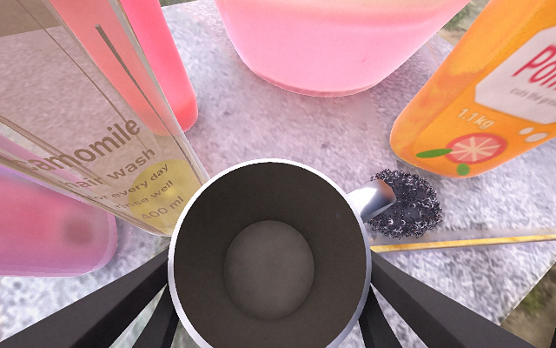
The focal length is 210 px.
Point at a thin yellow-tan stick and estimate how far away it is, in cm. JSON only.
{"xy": [421, 247], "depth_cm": 18.8}
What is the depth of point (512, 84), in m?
0.136
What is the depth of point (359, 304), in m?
0.075
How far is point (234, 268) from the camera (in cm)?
16.1
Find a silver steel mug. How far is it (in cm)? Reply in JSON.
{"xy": [279, 261], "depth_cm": 16.6}
